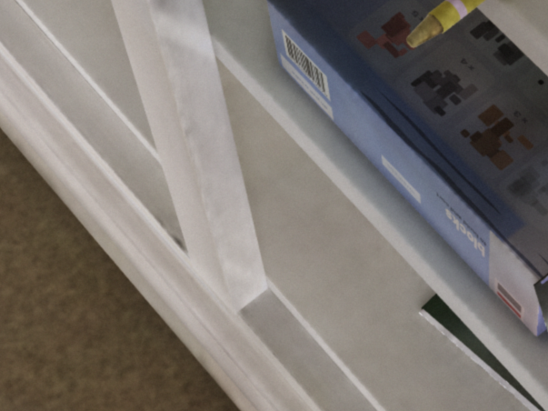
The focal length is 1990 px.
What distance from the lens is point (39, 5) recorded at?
1.351 meters

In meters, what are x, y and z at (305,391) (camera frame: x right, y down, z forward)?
(0.020, 0.114, 1.224)

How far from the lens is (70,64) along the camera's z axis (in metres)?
1.343

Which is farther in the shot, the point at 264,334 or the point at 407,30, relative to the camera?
the point at 264,334

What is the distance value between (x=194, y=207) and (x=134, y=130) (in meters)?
0.178

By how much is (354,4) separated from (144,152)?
0.416 metres

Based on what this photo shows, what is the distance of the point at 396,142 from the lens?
2.916 feet

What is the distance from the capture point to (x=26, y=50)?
135.1 cm

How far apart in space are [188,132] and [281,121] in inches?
3.10

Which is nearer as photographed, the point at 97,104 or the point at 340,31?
the point at 340,31

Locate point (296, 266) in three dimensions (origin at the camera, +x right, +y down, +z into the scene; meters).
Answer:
(0.014, 0.038, 1.245)

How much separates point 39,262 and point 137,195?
129 millimetres

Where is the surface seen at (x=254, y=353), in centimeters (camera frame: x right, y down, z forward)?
(-1.2, 9.4, 126.3)

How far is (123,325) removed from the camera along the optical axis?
136.1cm

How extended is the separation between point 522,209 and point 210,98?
0.749 ft

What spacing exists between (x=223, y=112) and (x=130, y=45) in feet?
0.218

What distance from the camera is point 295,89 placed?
0.968m

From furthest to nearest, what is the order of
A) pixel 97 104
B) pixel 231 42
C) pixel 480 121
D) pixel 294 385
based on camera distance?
pixel 97 104
pixel 294 385
pixel 231 42
pixel 480 121

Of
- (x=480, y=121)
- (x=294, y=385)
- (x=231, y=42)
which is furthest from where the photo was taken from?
(x=294, y=385)

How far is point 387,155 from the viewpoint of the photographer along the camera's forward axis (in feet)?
2.999

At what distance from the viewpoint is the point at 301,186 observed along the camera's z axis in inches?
50.01

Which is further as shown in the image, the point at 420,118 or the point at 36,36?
the point at 36,36

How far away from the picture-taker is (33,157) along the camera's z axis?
4.631ft
